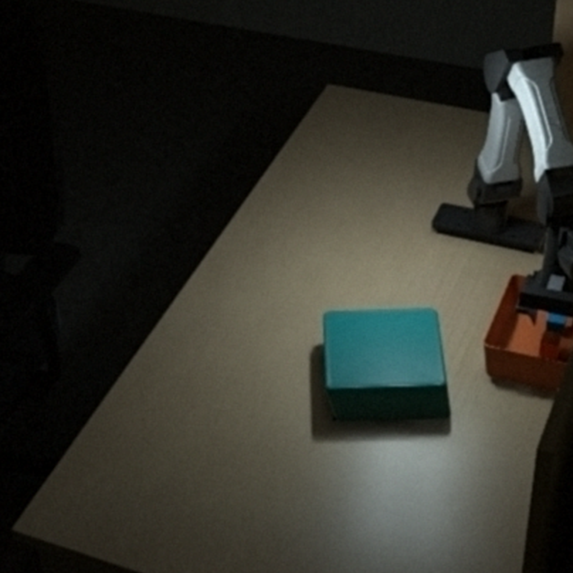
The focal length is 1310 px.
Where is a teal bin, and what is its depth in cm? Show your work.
Pixel: (402, 365)
Edges: (324, 366), (443, 363)
Size in the image = √((443 - 324)² + (366 - 363)²) = 119 px
True size ≈ 18.3 cm
Distance from the camera = focal length × true size / size in the image = 1310 × 18.3 / 119 = 201.5 cm
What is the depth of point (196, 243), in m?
3.590
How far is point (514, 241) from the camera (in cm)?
231.6
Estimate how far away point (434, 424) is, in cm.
202.4
